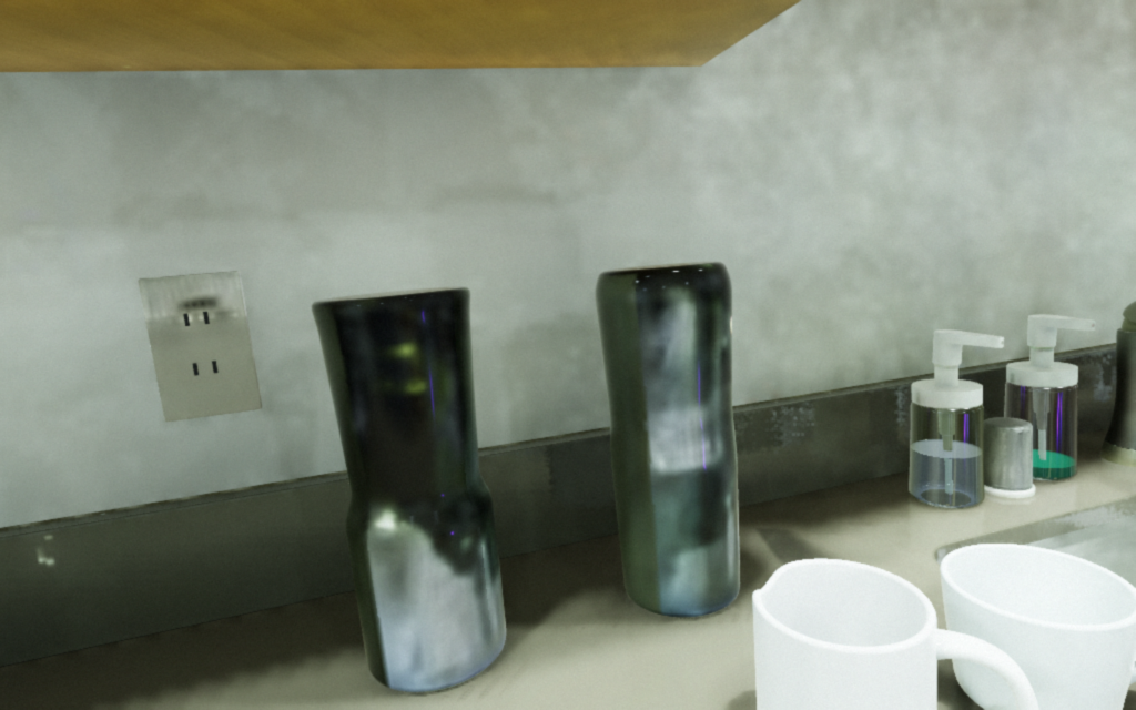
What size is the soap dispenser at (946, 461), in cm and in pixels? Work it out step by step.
True size ≈ 9.6 cm
Edge pixels: (945, 508), (948, 408)
Size in the image = √((948 − 945)² + (508 − 408)²) = 100 px
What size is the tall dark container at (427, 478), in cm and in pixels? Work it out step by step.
True size ≈ 25.3 cm
Edge pixels: (390, 291), (434, 691)
Size in the image = √((434 − 390)² + (691 − 291)²) = 402 px
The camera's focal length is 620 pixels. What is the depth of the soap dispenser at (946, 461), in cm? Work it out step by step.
Depth = focal length × true size / size in the image = 620 × 9.6 / 100 = 59.5 cm
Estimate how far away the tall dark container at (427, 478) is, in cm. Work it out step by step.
Depth = focal length × true size / size in the image = 620 × 25.3 / 402 = 39.0 cm
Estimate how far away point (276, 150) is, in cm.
50.2
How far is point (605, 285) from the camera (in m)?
0.44
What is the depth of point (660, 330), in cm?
41.6
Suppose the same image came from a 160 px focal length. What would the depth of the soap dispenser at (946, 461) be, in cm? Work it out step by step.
Depth = focal length × true size / size in the image = 160 × 9.6 / 100 = 15.4 cm
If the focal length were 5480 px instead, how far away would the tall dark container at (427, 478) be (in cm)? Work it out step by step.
Depth = focal length × true size / size in the image = 5480 × 25.3 / 402 = 344.9 cm
